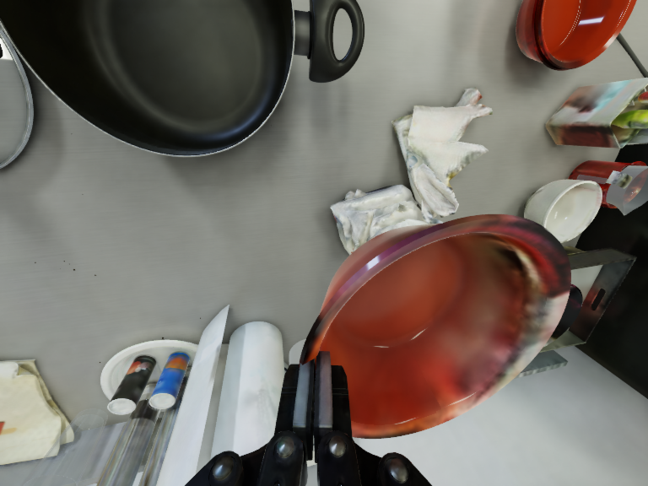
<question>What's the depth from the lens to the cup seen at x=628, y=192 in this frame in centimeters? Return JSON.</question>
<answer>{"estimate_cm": 48.6}</answer>
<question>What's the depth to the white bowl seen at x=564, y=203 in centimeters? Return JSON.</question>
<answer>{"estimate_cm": 52.4}</answer>
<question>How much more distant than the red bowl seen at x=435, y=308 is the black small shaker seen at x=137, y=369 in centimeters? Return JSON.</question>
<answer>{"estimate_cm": 26.4}</answer>
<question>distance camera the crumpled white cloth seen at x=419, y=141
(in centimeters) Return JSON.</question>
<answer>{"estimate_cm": 38.9}</answer>
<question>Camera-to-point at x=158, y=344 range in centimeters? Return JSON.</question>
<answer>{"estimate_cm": 46.4}</answer>
